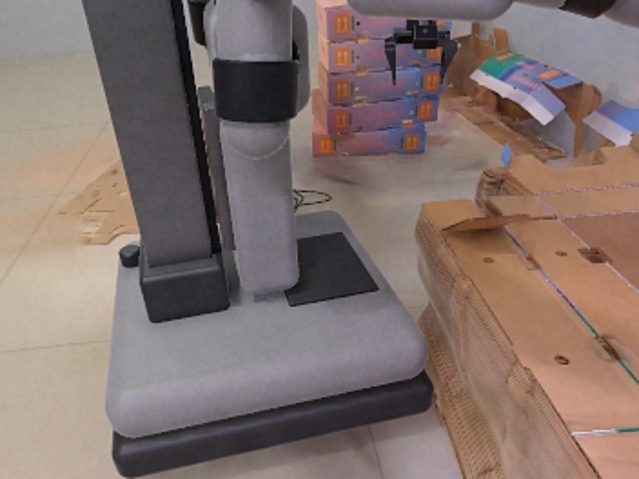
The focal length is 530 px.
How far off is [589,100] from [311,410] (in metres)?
1.38

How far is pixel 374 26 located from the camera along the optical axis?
5.531ft

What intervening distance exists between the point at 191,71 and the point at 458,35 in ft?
6.74

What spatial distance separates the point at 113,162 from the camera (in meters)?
1.95

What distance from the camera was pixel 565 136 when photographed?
5.981 ft

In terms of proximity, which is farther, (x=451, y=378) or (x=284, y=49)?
(x=451, y=378)

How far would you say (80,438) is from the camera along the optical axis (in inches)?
33.10

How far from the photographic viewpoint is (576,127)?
175.6 centimetres

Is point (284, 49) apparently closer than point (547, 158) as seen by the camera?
Yes

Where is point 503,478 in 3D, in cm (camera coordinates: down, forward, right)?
(30.7, 67.3, 23.5)

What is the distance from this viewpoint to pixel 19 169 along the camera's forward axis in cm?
192.9

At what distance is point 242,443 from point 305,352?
16.2 centimetres

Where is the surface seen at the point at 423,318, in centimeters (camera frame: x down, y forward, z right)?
(15.2, 101.2, 19.7)

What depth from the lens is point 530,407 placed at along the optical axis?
558 millimetres

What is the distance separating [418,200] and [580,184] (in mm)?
667

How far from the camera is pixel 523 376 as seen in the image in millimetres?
567
